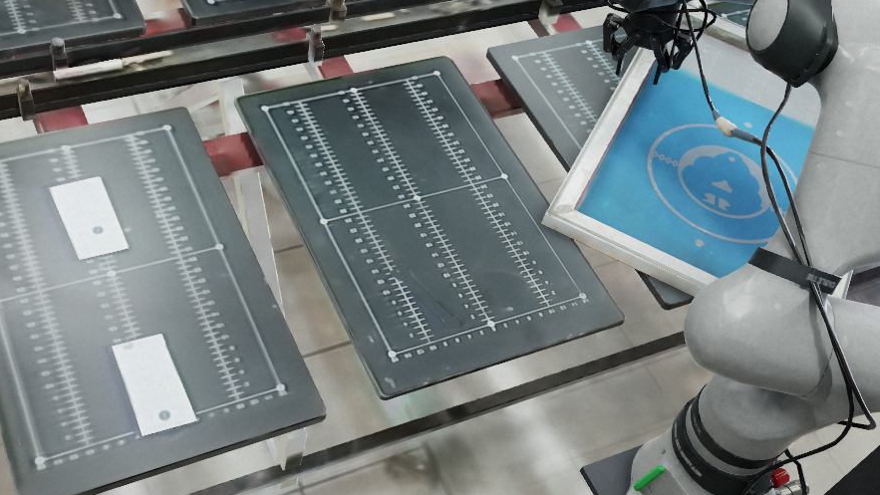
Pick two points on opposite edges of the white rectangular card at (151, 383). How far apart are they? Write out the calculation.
Real span ≈ 6.9 cm
Endpoints: (127, 392), (178, 375)
Apparent span = √((178 - 127)² + (392 - 375)²) = 54 px
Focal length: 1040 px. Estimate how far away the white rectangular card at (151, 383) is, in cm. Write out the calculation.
Distance from the camera = focal length · real span / apparent span = 1040 · 6.9 / 54 = 132.9 cm
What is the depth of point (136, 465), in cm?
130.1
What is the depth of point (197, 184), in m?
1.594
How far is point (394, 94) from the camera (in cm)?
177.9
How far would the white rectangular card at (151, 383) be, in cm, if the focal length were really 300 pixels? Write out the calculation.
Distance from the camera = focal length · real span / apparent span = 300 · 6.9 / 54 = 38.3 cm
